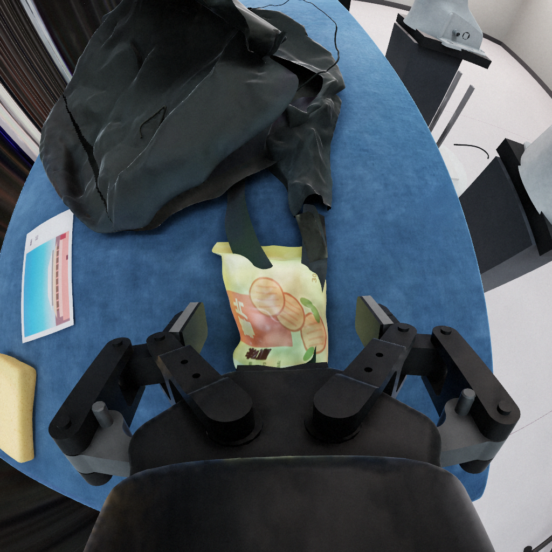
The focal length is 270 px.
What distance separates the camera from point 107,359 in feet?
0.282

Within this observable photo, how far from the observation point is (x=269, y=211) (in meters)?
0.236

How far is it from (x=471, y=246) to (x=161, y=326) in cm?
30.2

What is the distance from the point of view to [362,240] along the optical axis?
226 mm

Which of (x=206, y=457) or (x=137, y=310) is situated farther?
(x=137, y=310)

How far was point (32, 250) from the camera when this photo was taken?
0.230m

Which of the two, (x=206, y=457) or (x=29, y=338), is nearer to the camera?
(x=206, y=457)

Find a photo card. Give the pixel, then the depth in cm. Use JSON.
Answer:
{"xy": [45, 270], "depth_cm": 22.1}

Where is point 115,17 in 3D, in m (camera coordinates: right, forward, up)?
(-0.208, 0.187, 0.334)

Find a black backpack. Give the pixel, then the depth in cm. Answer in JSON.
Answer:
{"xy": [145, 143], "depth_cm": 21.2}

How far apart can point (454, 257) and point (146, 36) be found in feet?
1.360

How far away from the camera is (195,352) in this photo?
0.277 feet

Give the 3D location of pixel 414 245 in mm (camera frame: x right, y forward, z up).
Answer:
(127, 224, 28)

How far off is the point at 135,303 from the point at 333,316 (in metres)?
0.167

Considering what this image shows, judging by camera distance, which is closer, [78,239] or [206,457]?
[206,457]

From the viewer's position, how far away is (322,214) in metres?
0.234

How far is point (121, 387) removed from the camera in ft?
0.321

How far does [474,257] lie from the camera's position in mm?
220

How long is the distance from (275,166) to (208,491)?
24.7cm
